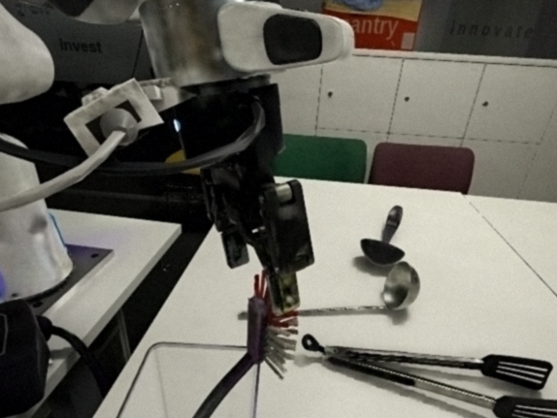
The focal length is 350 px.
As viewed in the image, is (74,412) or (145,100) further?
(74,412)

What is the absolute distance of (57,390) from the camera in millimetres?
648

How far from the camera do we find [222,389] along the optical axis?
0.300 meters

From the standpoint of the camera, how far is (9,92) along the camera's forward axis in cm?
48.7

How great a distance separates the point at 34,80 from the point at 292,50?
0.490 meters

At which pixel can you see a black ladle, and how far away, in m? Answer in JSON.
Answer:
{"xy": [378, 254], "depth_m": 0.716}

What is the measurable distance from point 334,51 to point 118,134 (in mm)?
121

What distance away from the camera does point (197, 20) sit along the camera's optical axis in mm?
193

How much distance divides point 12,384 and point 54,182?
1.341ft

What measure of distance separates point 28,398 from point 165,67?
41.9cm

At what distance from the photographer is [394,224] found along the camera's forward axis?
34.35 inches

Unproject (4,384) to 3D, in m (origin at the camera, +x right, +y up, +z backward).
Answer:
(-0.305, -0.195, -0.371)

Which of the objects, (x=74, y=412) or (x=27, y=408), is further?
(x=74, y=412)

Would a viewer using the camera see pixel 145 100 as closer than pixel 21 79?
Yes

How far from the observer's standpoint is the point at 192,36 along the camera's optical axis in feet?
0.642

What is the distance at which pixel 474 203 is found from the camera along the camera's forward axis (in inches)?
44.07

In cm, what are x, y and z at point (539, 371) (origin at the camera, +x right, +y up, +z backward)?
(36.3, -22.8, -47.2)

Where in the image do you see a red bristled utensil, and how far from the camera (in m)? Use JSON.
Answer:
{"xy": [263, 320], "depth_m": 0.292}

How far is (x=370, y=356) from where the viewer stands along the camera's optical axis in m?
0.513
